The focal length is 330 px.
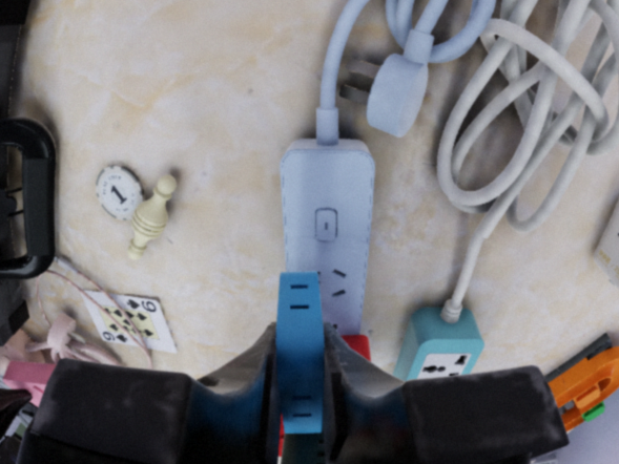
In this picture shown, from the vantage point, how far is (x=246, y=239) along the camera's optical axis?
0.204 meters

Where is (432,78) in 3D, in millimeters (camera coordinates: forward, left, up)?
(150, -63, 80)

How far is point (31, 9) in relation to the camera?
13.0 centimetres

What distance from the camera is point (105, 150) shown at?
0.180 metres

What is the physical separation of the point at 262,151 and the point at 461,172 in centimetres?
11.3

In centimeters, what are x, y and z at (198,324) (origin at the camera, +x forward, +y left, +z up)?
(24.6, 8.9, -7.4)

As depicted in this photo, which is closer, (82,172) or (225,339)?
(82,172)

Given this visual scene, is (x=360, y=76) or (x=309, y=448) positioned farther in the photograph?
(x=360, y=76)

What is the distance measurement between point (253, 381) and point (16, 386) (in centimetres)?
42.4

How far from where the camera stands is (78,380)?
0.031 metres

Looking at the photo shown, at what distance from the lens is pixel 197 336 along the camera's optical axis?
253 millimetres

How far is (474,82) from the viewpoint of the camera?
0.434 ft

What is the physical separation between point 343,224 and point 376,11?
110 millimetres

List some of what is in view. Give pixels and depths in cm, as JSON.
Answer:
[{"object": "light blue socket strip", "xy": [317, 195], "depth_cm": 15.6}, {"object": "small cream figurine", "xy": [148, 213], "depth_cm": 17.8}, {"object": "coiled blue cable", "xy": [390, 84], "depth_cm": 12.4}, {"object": "bundled white cord", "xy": [573, 12], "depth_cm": 7.9}, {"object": "blue plug", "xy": [305, 297], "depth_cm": 12.4}]

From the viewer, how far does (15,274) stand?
195 millimetres

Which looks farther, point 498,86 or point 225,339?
point 225,339

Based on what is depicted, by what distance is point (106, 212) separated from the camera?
202 millimetres

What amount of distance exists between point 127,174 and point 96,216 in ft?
0.170
